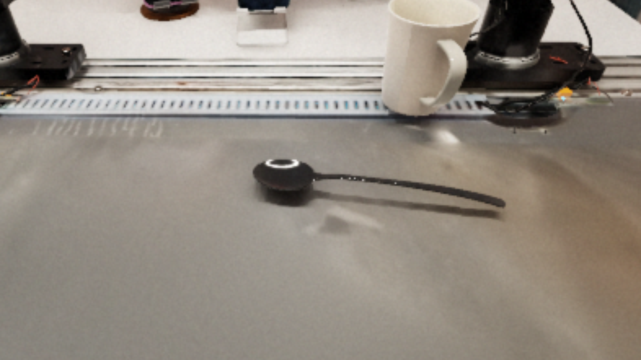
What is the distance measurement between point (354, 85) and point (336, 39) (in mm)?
123

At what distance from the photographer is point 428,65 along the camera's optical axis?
0.445m

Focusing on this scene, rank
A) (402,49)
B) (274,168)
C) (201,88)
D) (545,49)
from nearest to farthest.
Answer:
(274,168) < (402,49) < (201,88) < (545,49)

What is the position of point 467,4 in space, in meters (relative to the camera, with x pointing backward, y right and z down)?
(-0.461, 0.134, -0.168)

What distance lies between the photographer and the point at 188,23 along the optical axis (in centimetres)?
66.5

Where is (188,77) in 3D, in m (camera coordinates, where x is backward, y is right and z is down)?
(-0.557, -0.172, -0.133)

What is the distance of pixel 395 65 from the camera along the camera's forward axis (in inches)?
18.10

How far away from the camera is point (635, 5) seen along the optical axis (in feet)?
2.737

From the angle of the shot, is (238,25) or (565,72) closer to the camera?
(565,72)

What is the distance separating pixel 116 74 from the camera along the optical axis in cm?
54.5

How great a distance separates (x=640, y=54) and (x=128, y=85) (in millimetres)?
640

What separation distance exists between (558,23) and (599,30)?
4.9cm

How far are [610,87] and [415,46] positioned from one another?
0.278 m

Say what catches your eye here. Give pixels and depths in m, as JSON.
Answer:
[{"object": "black spoon", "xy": [286, 170], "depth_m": 0.405}, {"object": "white mug", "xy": [421, 65], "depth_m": 0.446}]

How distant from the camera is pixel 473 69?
20.99 inches

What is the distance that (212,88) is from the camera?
53.4cm

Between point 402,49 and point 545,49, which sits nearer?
point 402,49

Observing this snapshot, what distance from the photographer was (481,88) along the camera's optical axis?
1.841ft
